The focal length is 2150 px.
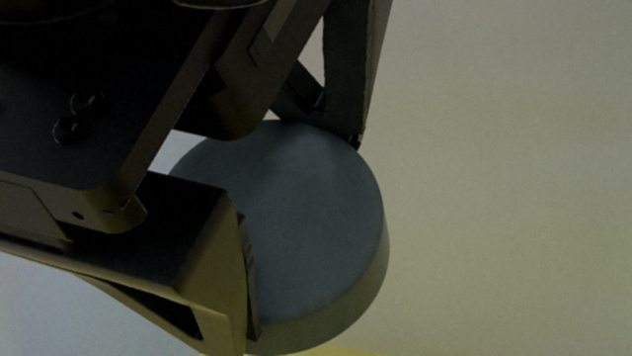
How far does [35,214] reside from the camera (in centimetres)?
37.0

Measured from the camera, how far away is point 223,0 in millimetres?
353

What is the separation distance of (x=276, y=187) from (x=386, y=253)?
28 mm

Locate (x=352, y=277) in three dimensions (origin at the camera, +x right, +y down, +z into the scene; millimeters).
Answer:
(8, 21, 447)

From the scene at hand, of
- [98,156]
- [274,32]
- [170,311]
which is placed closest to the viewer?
[98,156]

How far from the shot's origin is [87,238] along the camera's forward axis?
38.2 cm

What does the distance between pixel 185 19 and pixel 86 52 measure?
0.060 ft

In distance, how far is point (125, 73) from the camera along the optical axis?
1.198 feet

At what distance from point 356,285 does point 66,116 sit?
107 mm

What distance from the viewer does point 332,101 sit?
45.4cm

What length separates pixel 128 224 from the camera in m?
0.361

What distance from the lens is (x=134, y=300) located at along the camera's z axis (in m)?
0.435

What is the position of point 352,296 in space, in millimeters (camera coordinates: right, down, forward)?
(8, 25, 450)

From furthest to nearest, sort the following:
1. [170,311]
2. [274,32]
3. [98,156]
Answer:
[170,311] > [274,32] > [98,156]

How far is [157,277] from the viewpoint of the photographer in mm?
372

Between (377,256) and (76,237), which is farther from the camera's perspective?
(377,256)

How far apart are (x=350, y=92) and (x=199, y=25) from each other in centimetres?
8.6

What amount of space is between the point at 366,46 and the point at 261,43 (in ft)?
0.185

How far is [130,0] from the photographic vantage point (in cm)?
36.3

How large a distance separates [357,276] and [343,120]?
0.035m

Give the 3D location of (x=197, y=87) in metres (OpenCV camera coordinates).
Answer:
(-0.021, -0.016, 0.375)

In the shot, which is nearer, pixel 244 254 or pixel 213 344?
pixel 244 254
